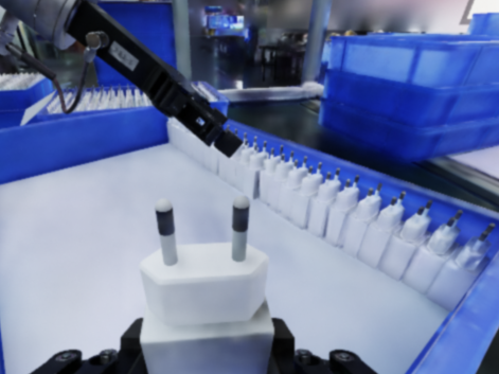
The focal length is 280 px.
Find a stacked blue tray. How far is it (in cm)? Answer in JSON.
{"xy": [415, 109], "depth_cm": 51.4}
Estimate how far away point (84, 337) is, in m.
0.242
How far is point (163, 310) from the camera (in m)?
0.075
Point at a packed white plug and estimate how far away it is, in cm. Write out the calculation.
Pixel: (379, 228)
Opposite edges: (363, 262), (405, 194)
Span in the image = √((405 − 363)² + (262 − 194)²) = 80 px
Actual span ≈ 8.5 cm
Distance from the camera = focal length × actual span / span in the image = 280 × 8.5 / 80 = 29.8 cm
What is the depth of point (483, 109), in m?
0.552
